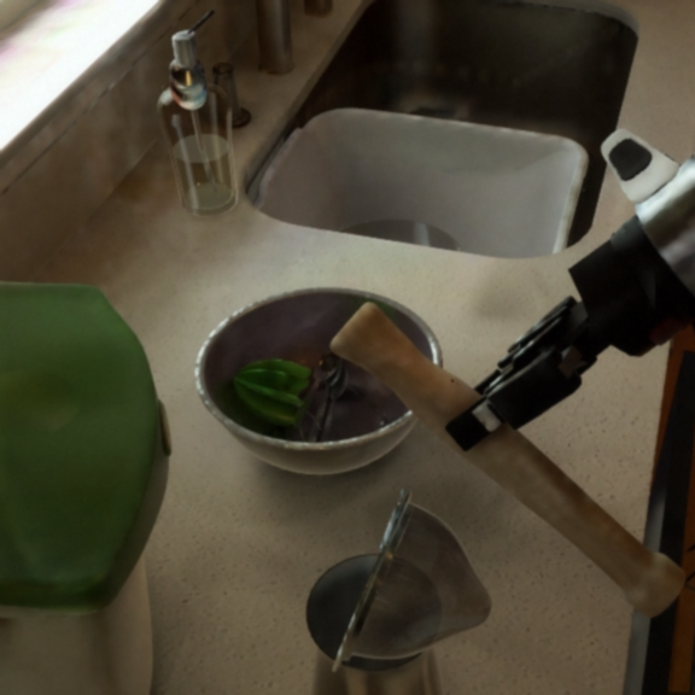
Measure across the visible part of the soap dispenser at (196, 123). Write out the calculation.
Real size ≈ 19.4 cm
Edges: (180, 31), (213, 215)
Size in the image = √((213 - 180)² + (215 - 31)²) = 187 px
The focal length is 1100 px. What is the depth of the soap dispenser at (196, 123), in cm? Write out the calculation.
Depth = focal length · real size / size in the image = 1100 · 19.4 / 187 = 114.1 cm
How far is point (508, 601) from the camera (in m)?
0.817
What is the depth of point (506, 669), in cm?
77.4
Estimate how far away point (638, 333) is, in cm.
66.0
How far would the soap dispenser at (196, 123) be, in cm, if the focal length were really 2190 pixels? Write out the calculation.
Depth = focal length · real size / size in the image = 2190 · 19.4 / 187 = 227.2 cm
